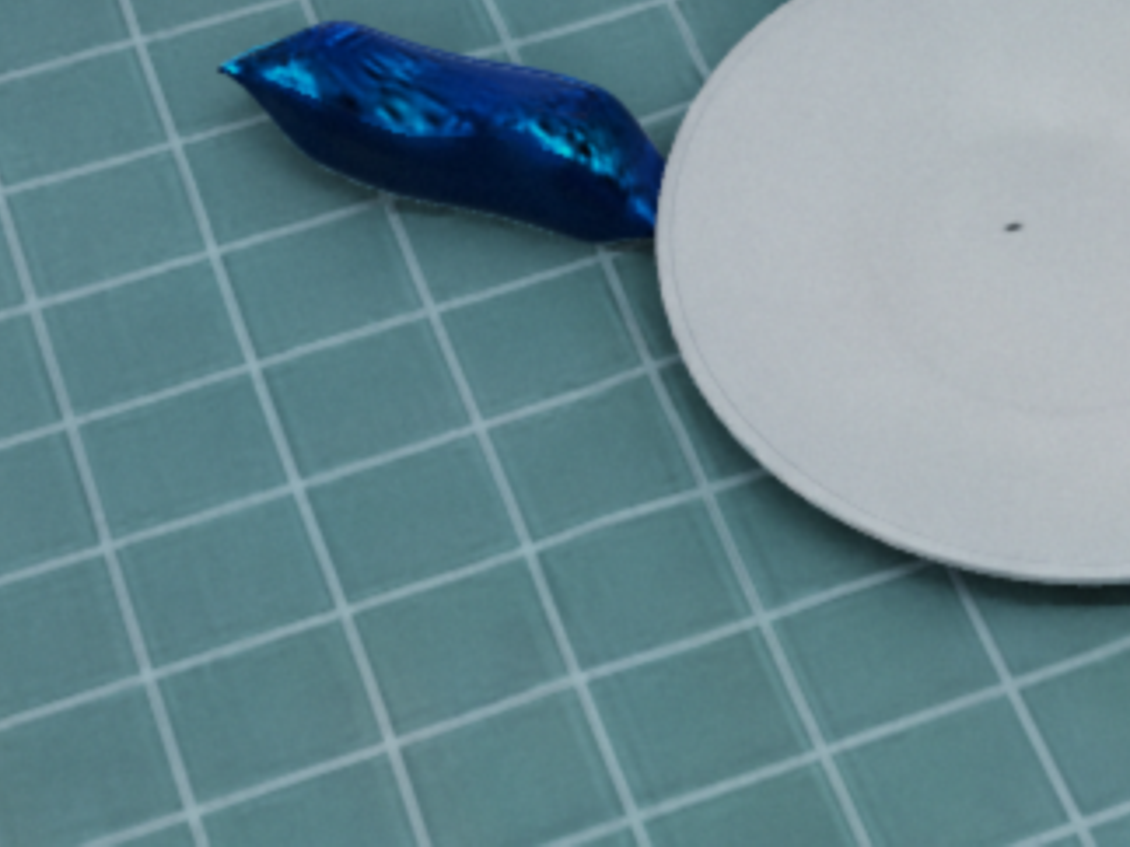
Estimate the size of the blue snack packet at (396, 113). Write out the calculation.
Physical span: about 12.0 cm
Edge pixels: (217, 68), (660, 181)
Span in pixels = sqrt((660 - 217)^2 + (181 - 68)^2) = 457 px
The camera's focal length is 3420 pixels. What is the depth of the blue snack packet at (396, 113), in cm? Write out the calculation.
Depth = focal length * physical span / span in pixels = 3420 * 12.0 / 457 = 89.8 cm
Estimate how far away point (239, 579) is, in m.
0.831
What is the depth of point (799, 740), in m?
0.799
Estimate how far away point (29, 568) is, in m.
0.834
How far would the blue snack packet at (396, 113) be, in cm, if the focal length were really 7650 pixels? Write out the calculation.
Depth = focal length * physical span / span in pixels = 7650 * 12.0 / 457 = 200.9 cm
